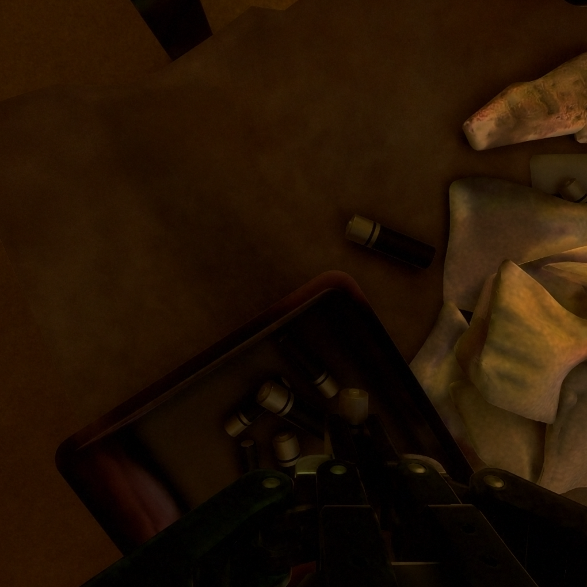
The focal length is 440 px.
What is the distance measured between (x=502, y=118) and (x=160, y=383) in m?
0.218

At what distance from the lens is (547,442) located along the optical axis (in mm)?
214

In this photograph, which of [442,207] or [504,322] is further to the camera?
[442,207]

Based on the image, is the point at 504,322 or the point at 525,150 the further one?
the point at 525,150

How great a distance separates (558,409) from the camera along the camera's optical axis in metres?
0.210

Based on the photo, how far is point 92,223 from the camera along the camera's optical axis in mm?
246

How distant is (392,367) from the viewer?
0.213 m

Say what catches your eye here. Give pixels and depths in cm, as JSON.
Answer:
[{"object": "battery", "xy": [238, 418], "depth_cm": 24.9}]

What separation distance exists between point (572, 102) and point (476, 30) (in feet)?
0.207

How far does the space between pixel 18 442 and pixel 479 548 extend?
100.4cm

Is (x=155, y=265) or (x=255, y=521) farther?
(x=155, y=265)

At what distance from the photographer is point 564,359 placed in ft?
0.609

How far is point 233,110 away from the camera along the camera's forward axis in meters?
0.239

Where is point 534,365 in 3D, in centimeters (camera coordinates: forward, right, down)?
(18.4, 10.1, 3.0)

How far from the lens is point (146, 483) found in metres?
0.249

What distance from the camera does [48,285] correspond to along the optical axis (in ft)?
0.822

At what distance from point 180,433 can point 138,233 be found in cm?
11.9

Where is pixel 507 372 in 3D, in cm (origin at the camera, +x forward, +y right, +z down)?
(18.4, 9.0, 3.3)
